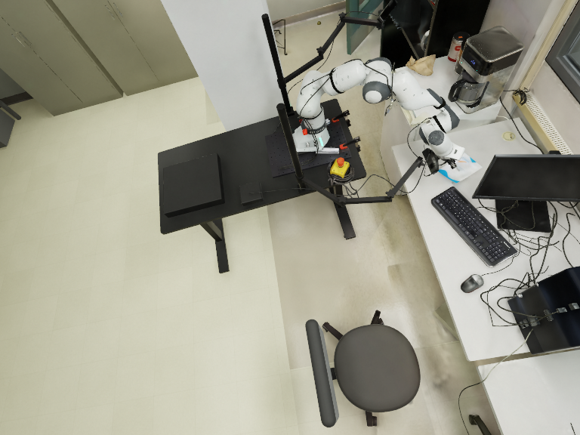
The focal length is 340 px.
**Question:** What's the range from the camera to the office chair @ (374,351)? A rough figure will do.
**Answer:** 182 cm

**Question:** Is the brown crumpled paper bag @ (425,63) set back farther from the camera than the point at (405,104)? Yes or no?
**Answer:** Yes

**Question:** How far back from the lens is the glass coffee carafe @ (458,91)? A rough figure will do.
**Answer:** 188 cm

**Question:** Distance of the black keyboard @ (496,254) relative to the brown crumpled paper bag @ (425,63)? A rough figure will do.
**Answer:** 121 cm

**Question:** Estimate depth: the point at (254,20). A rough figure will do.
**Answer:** 176 cm

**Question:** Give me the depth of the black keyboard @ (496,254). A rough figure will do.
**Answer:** 171 cm

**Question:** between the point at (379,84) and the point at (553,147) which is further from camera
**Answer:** The point at (553,147)

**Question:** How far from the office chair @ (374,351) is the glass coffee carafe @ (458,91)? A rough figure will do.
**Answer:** 148 cm

